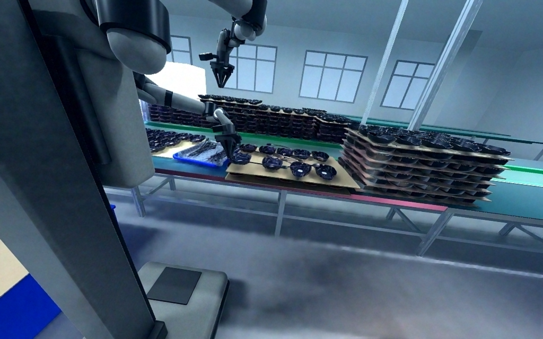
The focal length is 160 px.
For the spot at pixel (15,239) and the dark rounded shell near (325,175), whose distance to the camera is larger?
=> It's the dark rounded shell near (325,175).
Estimate how far from the lens the spot at pixel (72,47) is.
=> Close to 0.269 metres.
What's the z-distance of the spot at pixel (244,15) from the camera?
=> Close to 0.408 metres.
Which is at a greater distance from the camera, the spot at pixel (92,223) or the spot at pixel (371,128)?
=> The spot at pixel (371,128), I'd say.
As seen in the photo, which lies farther from the camera: the spot at pixel (23,303) or the spot at pixel (66,251)?
=> The spot at pixel (23,303) is the more distant one.
